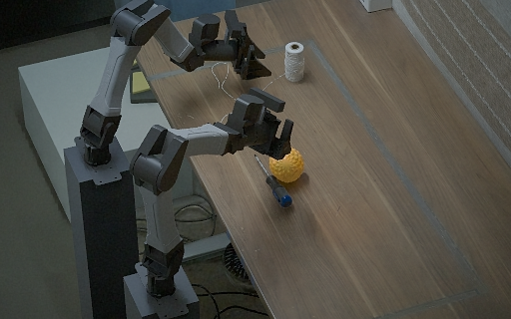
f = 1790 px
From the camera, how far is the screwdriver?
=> 4.38 m
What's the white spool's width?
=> 0.05 m
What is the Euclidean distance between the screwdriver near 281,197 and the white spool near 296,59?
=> 0.50 m
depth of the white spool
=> 4.72 m
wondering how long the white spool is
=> 0.11 m
